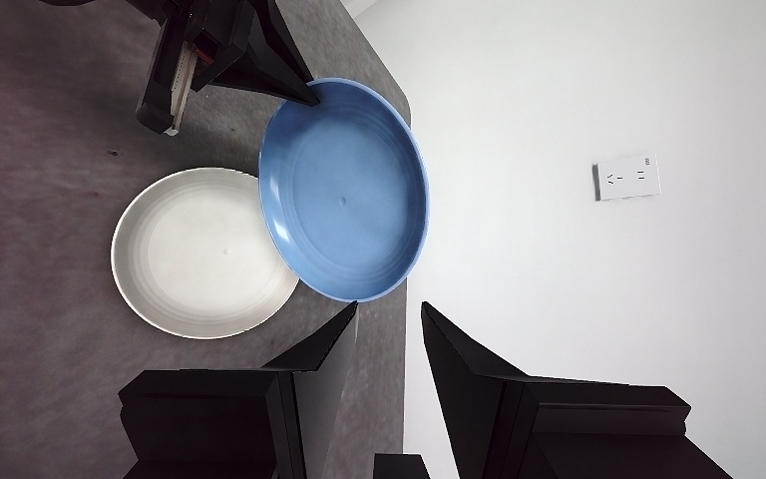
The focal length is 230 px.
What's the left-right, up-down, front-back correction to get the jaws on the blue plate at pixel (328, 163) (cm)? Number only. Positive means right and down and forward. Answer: -5.9, -7.9, 12.9
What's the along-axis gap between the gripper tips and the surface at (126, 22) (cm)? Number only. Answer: 17.0
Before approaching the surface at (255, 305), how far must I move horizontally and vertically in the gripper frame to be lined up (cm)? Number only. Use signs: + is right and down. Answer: -17.9, 10.5
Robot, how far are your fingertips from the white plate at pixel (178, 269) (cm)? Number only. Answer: 25.8
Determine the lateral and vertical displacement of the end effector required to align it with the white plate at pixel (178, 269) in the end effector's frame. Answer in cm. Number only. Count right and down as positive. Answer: -22.8, 3.1
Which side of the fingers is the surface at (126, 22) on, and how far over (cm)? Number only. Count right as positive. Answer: -26.1
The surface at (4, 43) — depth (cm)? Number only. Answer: 17.2
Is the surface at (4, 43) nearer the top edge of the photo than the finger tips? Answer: yes
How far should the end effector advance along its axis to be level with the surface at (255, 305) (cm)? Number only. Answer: 16.1
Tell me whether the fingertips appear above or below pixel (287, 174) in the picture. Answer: below
